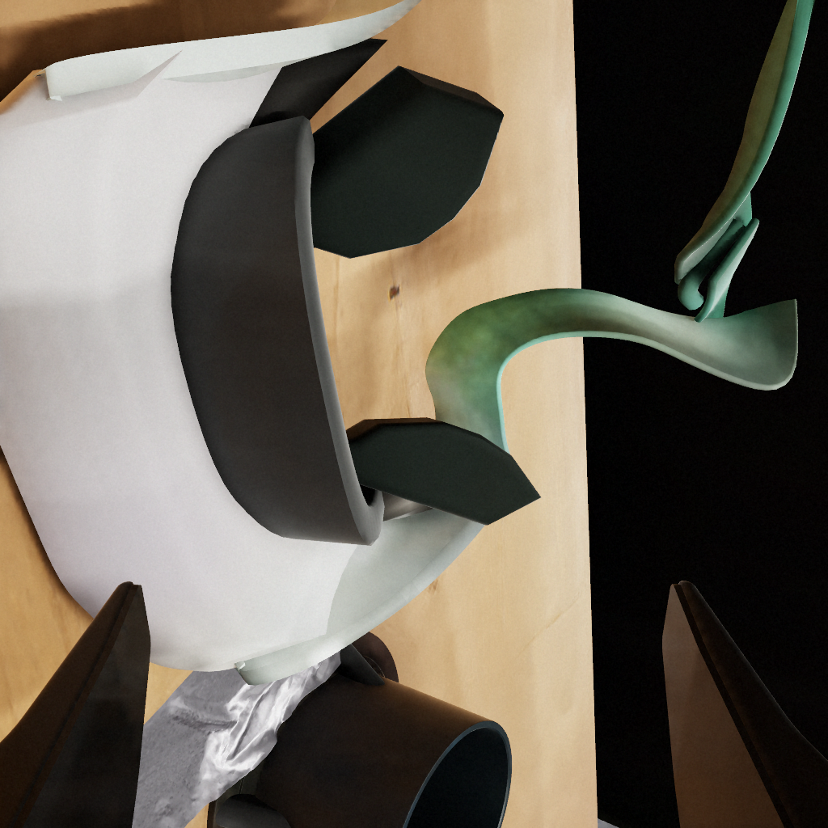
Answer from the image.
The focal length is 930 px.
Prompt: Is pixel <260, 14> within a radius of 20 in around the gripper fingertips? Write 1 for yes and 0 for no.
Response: 1

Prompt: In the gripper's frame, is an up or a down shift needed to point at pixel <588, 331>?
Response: Down.

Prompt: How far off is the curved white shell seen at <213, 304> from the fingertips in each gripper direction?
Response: 1.9 in left, then 0.2 in up, then 4.2 in forward.

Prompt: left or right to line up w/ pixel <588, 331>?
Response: Right.

